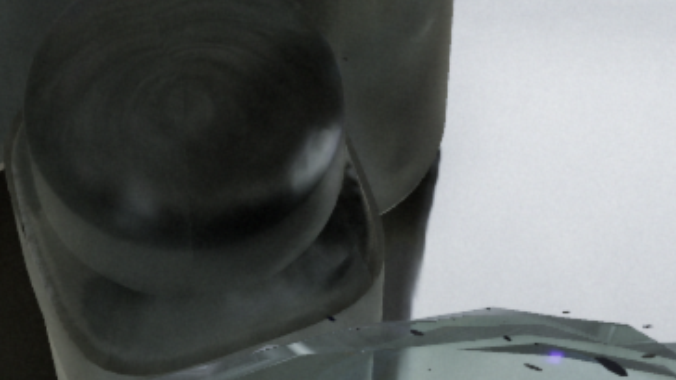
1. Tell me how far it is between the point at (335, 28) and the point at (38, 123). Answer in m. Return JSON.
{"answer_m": 0.056}
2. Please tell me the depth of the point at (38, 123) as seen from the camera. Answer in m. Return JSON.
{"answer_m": 0.351}
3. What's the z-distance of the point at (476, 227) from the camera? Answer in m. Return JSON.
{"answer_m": 0.461}
